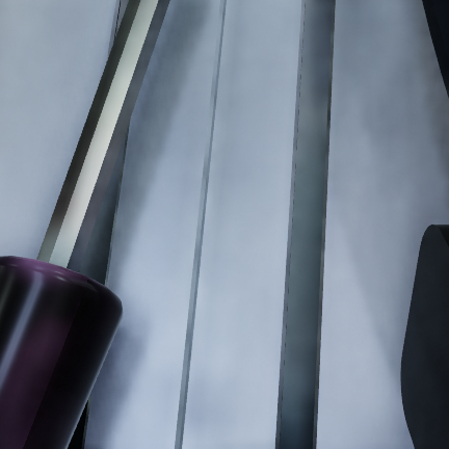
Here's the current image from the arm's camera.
1. the move, not forward, that aims the claw at the screwdriver? [centimeters]
Left: 1.0 cm, then down: 1.6 cm.
2. How far apart sideways are the gripper tips and point (x=398, y=249), and in what direction? [centimeters]
Right: 3.5 cm.
3. How far ahead of the fingertips, along the approach axis, is the screwdriver? [centimeters]
Approx. 1.6 cm.
